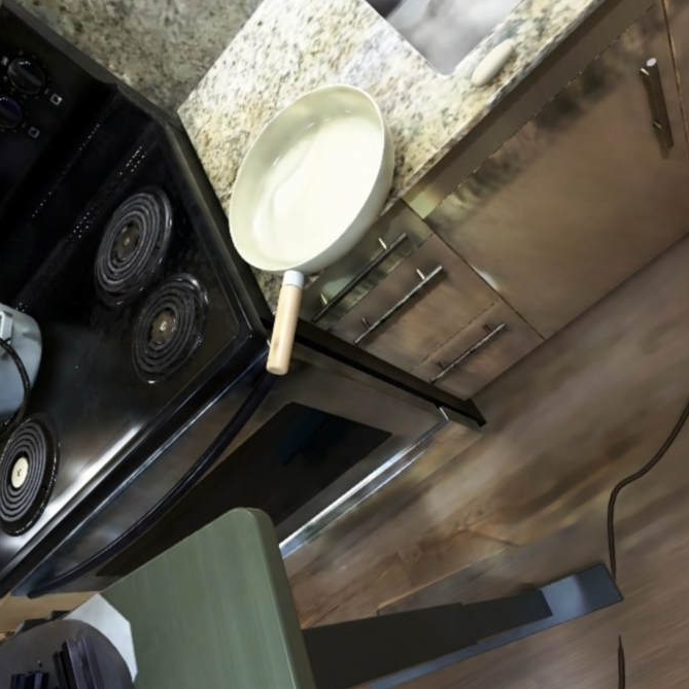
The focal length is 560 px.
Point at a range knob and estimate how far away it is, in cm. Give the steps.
Location: (29, 76)
Edges: (15, 86), (36, 65)
Span in the image = √((36 - 15)² + (86 - 65)²) = 30 px
Physical span ≈ 5.0 cm
Depth = focal length × physical span / span in the image = 560 × 5.0 / 30 = 93.3 cm
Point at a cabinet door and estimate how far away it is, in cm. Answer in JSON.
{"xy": [557, 204], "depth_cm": 95.5}
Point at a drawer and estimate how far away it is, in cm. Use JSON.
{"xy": [454, 376], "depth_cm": 129.9}
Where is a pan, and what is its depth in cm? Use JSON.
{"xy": [342, 138], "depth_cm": 83.4}
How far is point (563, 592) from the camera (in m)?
1.187
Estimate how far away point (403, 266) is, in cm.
91.6
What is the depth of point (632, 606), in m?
1.202
